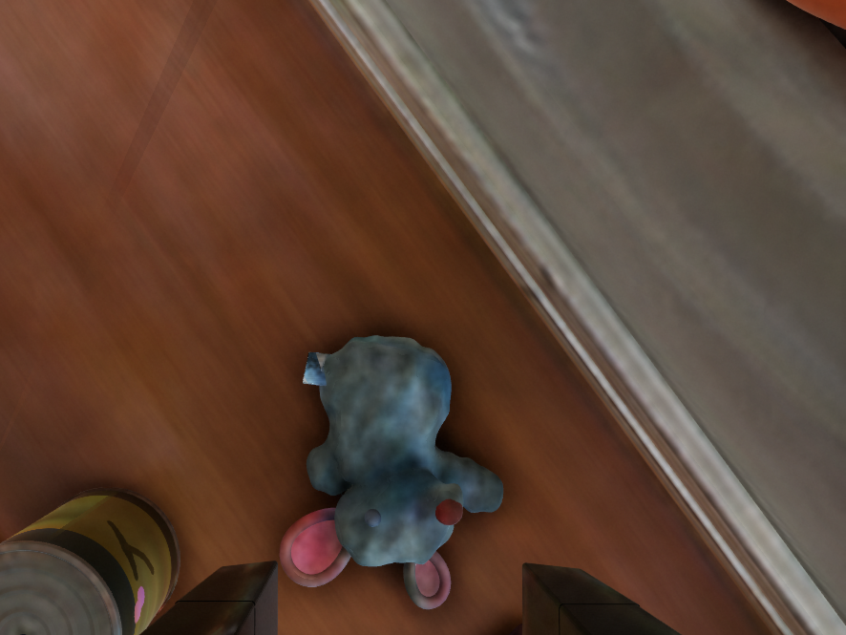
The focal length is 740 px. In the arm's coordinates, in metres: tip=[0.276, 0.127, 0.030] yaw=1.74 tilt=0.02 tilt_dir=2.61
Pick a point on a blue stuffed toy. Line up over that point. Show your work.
Blue stuffed toy: at (409, 496)
Going straight down, the gripper lands at: (387, 549)
Gap right in the image ≈ 0.006 m
Gap up in the image ≈ 0.014 m
Image right, in the arm's axes = (cos(yaw), sin(yaw)) = (cos(1.74), sin(1.74)) = (-0.168, 0.986)
Image up, in the arm's axes = (-sin(yaw), cos(yaw)) = (-0.986, -0.168)
Move = gap right × image right + gap up × image up = 0.006 × (-0.168, 0.986) + 0.014 × (-0.986, -0.168) = (-0.015, 0.004) m
Goal = tip + move = (0.276, 0.127) + (-0.015, 0.004) = (0.261, 0.131) m
Length of the move = √((-0.015)² + 0.004²) = 0.016 m
Lined up before moving (within 0.02 m)? 0.016 < 0.02, so yes
